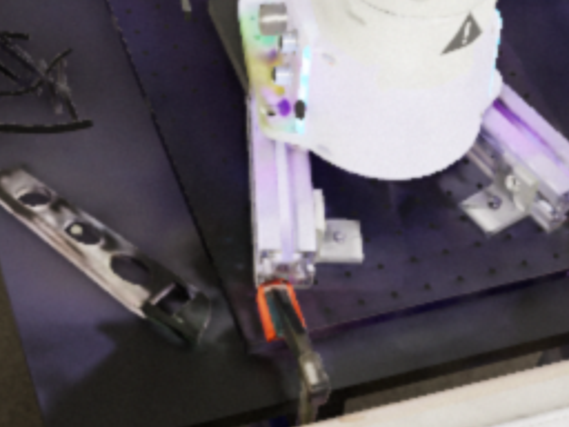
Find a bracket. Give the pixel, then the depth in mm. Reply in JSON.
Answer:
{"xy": [132, 296], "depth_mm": 1015}

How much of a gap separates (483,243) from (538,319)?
0.07 m

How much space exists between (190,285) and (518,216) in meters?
0.25

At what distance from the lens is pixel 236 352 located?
1.00 meters

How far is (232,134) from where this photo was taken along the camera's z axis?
111.7 cm

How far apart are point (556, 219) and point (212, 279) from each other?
25.5cm

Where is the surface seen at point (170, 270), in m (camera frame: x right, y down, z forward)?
(-0.083, 0.041, 1.045)

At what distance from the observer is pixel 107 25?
1.20 metres

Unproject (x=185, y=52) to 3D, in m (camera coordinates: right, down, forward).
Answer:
(-0.080, -0.131, 1.170)

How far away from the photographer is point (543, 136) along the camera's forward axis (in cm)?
107.9

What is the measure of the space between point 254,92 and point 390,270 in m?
0.16

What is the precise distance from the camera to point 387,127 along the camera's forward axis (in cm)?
100.5

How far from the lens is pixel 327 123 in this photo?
1.02 m

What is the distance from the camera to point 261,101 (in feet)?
3.48

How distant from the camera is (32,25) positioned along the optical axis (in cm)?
119.3
